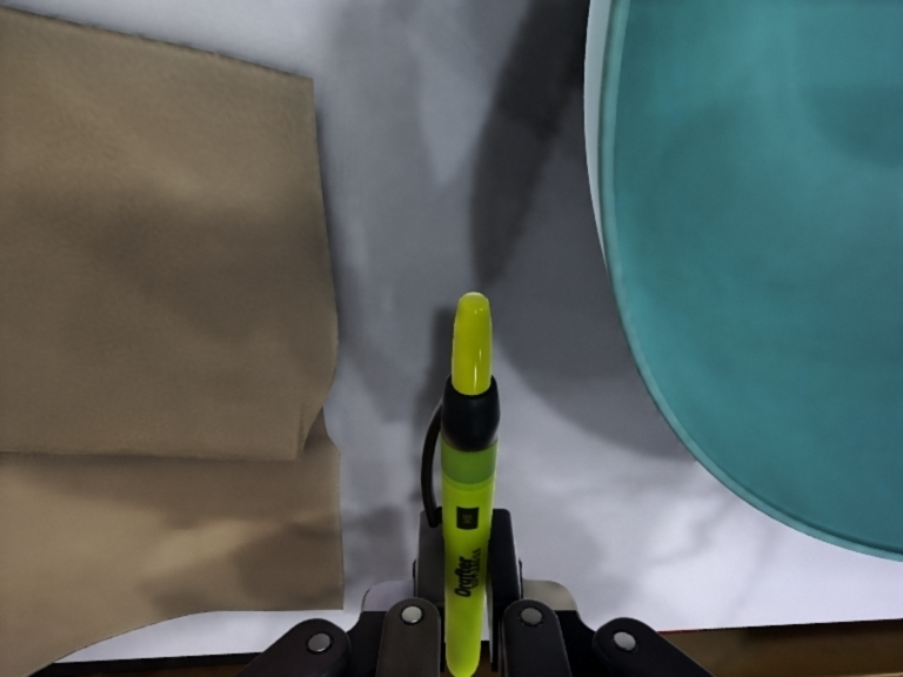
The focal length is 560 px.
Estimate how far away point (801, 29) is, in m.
0.108
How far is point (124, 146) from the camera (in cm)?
11.0
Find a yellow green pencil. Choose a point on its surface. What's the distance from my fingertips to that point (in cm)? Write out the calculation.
Where the fingertips would meet: pixel (465, 537), depth ≈ 16.2 cm
Yellow green pencil: pixel (463, 471), depth ≈ 12.0 cm
Forward = object depth − fingertip depth = 12.0 − 16.2 = -4.2 cm
Right of the fingertips ≈ -0.1 cm
Down from the fingertips ≈ -2.9 cm
Distance = √(forward² + right² + down²) = √((-4.2)² + (-0.1)² + (-2.9)²) = 5.1 cm
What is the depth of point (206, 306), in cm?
13.3
